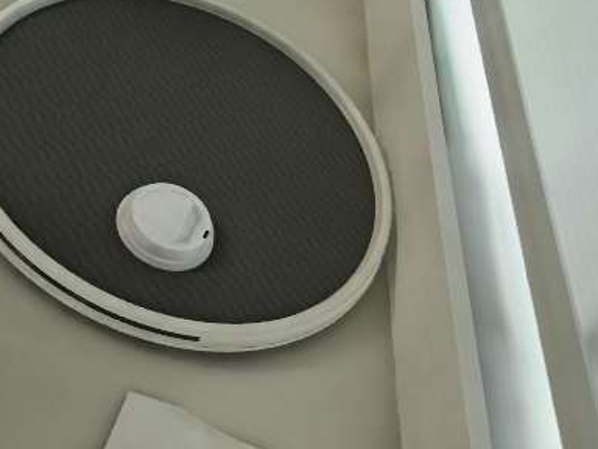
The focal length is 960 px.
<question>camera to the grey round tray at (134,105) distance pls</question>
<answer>Roughly 944 millimetres.</answer>
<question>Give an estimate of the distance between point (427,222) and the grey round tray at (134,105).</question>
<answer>Roughly 308 millimetres.</answer>
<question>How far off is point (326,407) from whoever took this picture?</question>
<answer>Roughly 854 millimetres.</answer>
